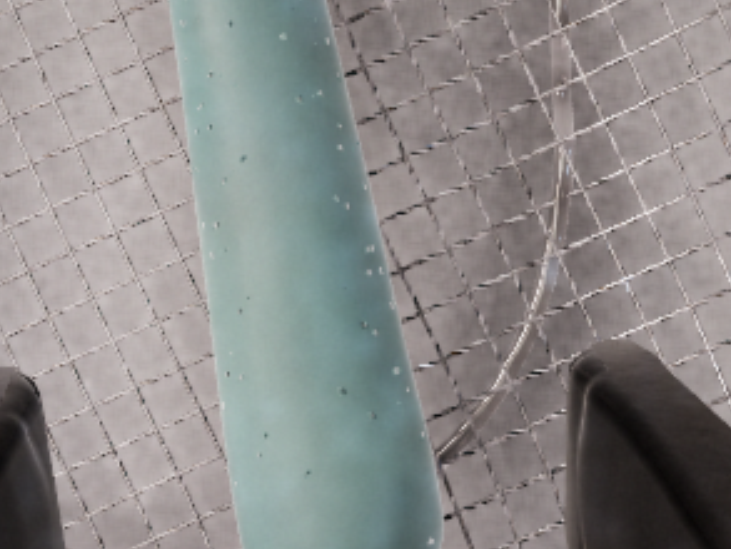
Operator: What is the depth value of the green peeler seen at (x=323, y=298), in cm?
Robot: I'd say 15.7 cm.
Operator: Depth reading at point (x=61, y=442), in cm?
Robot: I'd say 19.2 cm.
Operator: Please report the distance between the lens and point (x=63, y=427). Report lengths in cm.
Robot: Estimated at 19.2 cm.
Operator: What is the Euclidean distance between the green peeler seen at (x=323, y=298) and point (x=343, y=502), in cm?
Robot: Around 2.3 cm.
